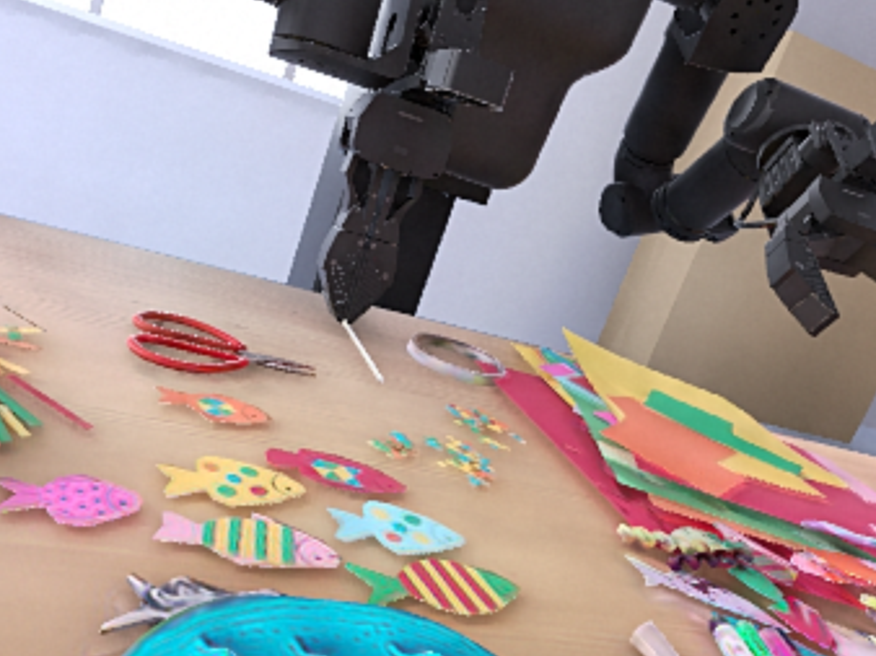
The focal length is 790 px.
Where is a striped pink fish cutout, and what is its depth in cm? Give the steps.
Pixel: (257, 535)
Endpoints: (158, 530), (331, 547)
Size in pixels = sqrt((331 - 158)^2 + (547 - 530)^2) = 174 px
True size: about 7.4 cm
Depth = focal length * true size / size in pixels = 790 * 7.4 / 174 = 33.6 cm
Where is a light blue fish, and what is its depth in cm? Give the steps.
Pixel: (390, 519)
Endpoints: (332, 514), (461, 544)
Size in pixels = sqrt((461 - 332)^2 + (544 - 514)^2) = 132 px
True size: about 6.5 cm
Depth = focal length * true size / size in pixels = 790 * 6.5 / 132 = 38.9 cm
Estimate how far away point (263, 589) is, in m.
0.30
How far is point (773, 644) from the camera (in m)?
0.38
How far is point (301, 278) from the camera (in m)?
1.10
